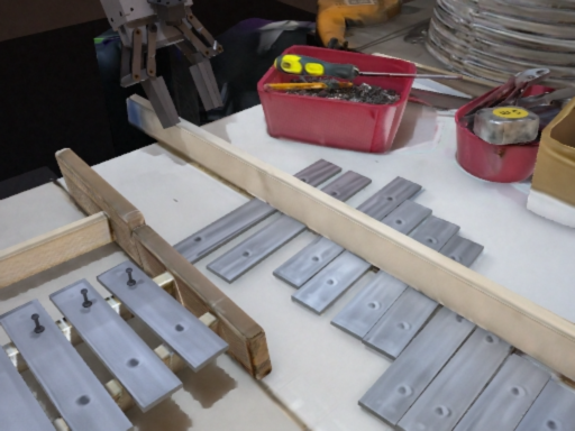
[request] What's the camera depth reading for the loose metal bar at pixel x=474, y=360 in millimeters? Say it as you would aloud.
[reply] Four hundred eighty-two millimetres.
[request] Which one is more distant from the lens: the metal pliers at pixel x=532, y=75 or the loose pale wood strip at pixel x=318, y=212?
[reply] The metal pliers.
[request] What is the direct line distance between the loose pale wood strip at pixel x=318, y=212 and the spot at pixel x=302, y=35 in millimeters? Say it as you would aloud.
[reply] One thousand seventy-four millimetres.
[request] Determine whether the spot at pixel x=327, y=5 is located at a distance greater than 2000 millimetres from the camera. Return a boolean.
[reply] False
